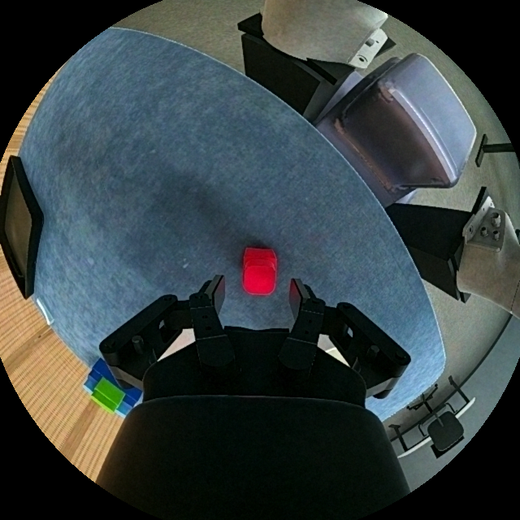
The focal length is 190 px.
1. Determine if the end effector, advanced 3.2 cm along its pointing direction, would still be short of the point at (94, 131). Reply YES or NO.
YES.
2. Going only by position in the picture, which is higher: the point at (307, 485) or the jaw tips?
In the picture, the jaw tips appear higher than the point at (307, 485).
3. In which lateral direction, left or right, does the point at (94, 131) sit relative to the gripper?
Relative to the gripper, the point at (94, 131) is on the left.
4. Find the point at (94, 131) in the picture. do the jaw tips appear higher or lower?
In the picture, the jaw tips appear lower than the point at (94, 131).
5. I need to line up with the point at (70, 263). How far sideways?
To be in line with the point at (70, 263), the fingertips should slide 34 cm to the left.
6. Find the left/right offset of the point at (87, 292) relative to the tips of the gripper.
Centering the tool tip on the point at (87, 292) calls for a sideways translation of 31 cm to the left.
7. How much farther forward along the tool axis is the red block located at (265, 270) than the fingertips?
Along the tool axis, the red block located at (265, 270) sits beyond the tool tip by 2 cm.
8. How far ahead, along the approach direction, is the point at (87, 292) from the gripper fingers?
Along where the gripper points, the separation between its tips and the point at (87, 292) is 7 cm.
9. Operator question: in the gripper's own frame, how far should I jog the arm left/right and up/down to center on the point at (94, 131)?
Aligning the claw with the point at (94, 131) in the gripper's own frame takes 25 cm to the left and 21 cm up.
